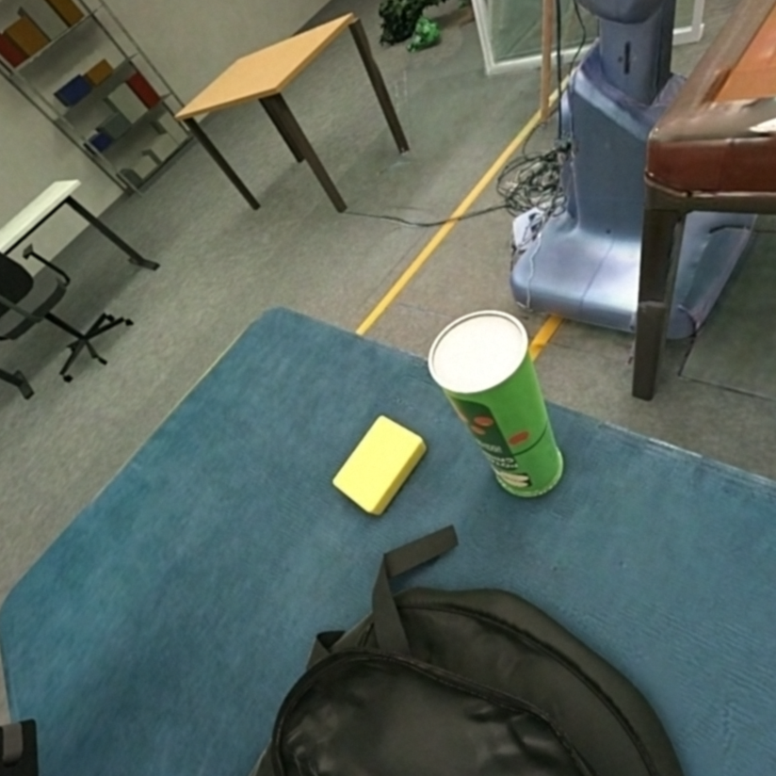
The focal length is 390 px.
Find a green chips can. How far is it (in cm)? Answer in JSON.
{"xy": [472, 372], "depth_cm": 26.2}
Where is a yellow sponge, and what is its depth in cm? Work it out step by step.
Location: (367, 479)
Opposite edges: (354, 500), (405, 429)
Span in pixels = √((405 - 354)² + (500 - 429)²) = 87 px
Physical span ≈ 10.3 cm
Depth = focal length × physical span / span in pixels = 390 × 10.3 / 87 = 46.2 cm
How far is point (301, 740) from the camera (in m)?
0.308
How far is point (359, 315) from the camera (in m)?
1.962
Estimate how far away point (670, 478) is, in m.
0.364
